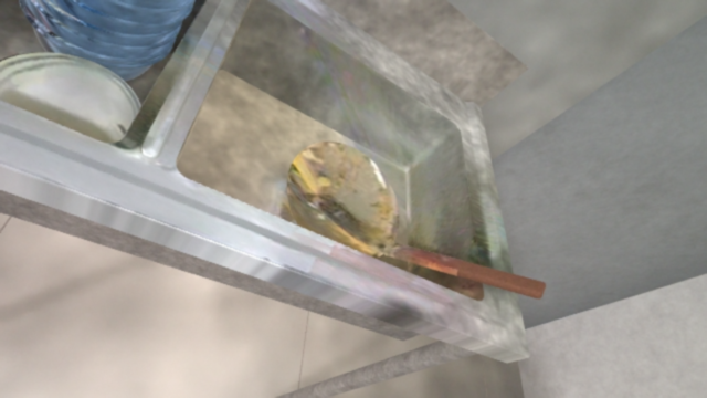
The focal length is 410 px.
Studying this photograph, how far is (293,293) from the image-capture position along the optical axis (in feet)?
2.115

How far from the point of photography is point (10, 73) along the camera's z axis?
52.2 centimetres

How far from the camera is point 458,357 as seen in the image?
27.34 inches

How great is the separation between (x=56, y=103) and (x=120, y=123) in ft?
0.257

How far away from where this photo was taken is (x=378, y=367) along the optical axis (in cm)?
83.4

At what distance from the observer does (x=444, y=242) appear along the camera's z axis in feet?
2.570

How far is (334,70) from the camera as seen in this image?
2.632 ft

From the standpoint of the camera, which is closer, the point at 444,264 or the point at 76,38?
the point at 76,38

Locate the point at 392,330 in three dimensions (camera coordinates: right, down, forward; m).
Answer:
(0.071, 0.237, 0.743)

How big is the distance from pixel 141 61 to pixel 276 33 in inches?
9.56

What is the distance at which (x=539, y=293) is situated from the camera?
0.596 metres

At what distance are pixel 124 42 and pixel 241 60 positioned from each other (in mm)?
255

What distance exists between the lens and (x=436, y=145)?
0.935m

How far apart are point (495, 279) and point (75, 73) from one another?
679 mm

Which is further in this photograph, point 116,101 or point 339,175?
point 339,175

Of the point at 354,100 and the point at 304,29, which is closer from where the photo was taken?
the point at 304,29

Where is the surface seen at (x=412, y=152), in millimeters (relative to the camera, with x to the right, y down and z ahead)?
(139, -111, 963)

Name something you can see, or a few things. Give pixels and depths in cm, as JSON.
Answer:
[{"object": "sink", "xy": [315, 71], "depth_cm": 80.6}, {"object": "strainer ladle", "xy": [361, 192], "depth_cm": 81.9}]
